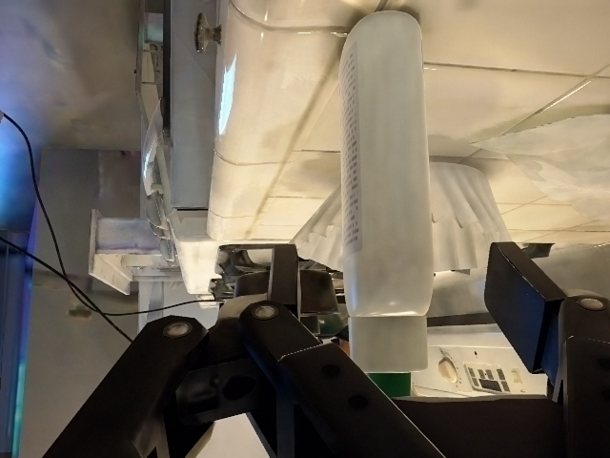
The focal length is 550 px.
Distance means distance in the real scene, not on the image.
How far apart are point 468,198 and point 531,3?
155 mm

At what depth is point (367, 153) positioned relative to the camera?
0.174 metres

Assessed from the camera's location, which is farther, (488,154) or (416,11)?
(488,154)

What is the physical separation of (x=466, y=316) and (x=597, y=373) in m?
1.135

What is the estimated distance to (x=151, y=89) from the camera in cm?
168.3

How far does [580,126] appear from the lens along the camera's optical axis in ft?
0.903

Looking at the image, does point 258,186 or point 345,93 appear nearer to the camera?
point 345,93

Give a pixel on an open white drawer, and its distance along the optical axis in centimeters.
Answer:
(103, 250), 133.8 centimeters

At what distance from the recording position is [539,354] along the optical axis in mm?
133

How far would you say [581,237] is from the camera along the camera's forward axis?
640 millimetres

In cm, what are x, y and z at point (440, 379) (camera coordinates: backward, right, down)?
(-120.6, 29.8, 32.9)

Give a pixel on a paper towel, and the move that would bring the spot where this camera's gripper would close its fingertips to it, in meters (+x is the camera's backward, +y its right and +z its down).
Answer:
[559,173], offset (-0.171, 0.131, -0.045)

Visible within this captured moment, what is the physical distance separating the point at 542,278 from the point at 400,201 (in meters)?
0.047

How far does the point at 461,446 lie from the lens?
8.5 cm

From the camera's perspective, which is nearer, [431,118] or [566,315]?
[566,315]

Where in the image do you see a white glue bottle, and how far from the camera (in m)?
(402,283), 0.164 m

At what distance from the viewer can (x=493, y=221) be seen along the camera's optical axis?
12.75 inches

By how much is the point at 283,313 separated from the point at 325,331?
1330 mm

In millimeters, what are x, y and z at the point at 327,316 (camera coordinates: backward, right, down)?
(-1405, 57, 223)

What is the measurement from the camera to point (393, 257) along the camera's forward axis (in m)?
0.164
